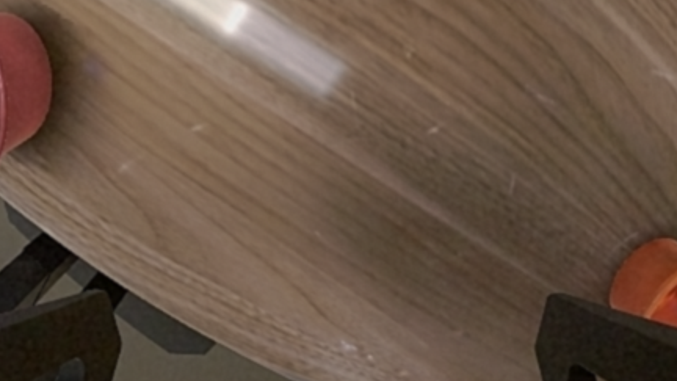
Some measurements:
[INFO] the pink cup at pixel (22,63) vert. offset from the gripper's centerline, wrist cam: Up: 5 cm.
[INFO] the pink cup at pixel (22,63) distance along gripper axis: 7 cm.
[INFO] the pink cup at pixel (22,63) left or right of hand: Left.
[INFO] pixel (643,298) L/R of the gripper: Right.
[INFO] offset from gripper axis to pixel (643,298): Right: 13 cm and down: 5 cm.
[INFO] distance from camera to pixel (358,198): 18 cm.
